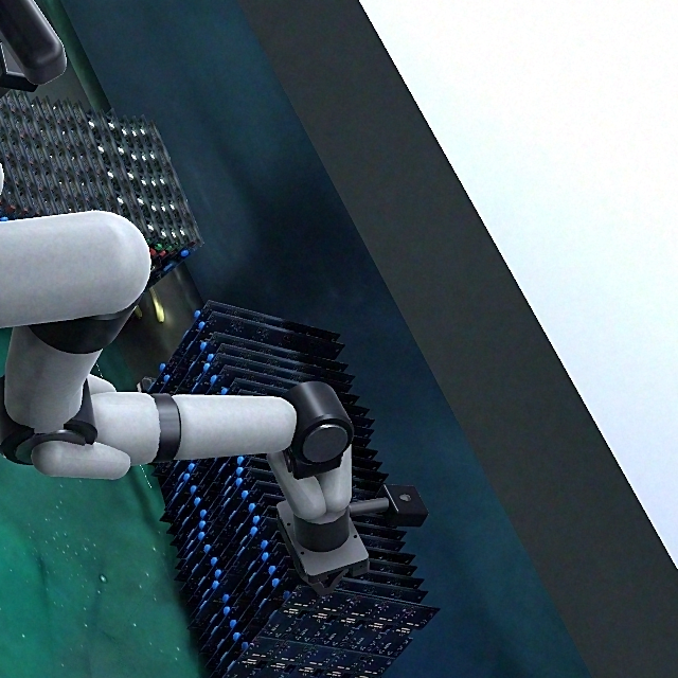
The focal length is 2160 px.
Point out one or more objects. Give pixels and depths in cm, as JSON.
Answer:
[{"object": "circuit board panel", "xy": [293, 648], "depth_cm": 231.6}]

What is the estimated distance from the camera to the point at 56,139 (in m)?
2.50

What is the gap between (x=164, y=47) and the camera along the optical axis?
312.9 cm

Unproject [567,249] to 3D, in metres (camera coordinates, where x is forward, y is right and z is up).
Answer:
(2.035, 0.215, 0.084)

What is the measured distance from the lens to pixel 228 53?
3.23 metres

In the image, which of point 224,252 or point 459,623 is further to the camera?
point 224,252

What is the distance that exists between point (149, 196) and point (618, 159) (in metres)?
0.73

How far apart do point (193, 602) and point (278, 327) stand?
0.35 meters

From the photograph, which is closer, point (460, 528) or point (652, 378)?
point (652, 378)

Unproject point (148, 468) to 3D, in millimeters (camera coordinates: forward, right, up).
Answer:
(2514, -221, -151)

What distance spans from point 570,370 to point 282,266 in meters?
0.99

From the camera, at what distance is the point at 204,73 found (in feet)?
10.34

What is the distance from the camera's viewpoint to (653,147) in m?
1.97

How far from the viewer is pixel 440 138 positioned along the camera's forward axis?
7.069 ft

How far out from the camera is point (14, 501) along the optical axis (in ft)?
7.68

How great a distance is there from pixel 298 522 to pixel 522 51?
20.25 inches

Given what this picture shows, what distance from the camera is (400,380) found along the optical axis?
2962 mm

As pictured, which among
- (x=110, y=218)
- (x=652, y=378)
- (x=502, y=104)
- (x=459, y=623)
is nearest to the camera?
(x=110, y=218)
